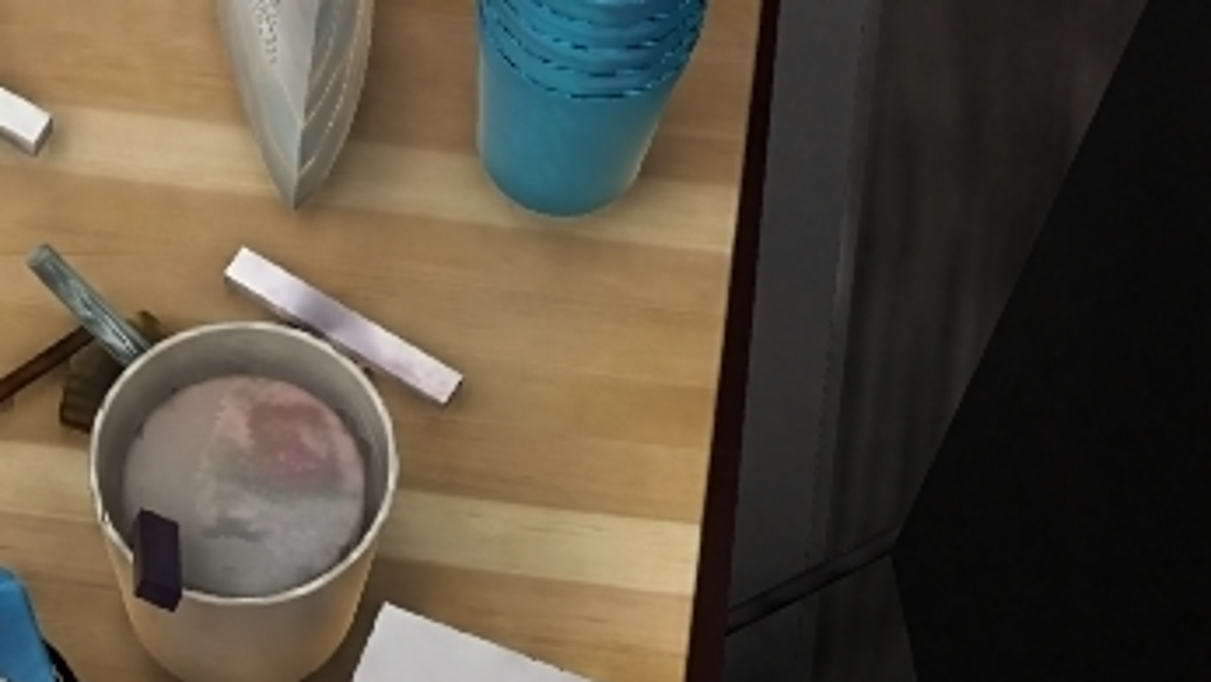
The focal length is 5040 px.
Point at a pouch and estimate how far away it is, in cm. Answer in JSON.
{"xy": [323, 5], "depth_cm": 163.7}
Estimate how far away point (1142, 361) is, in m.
2.266
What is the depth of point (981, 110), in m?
2.977
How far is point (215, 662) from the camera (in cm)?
167.7
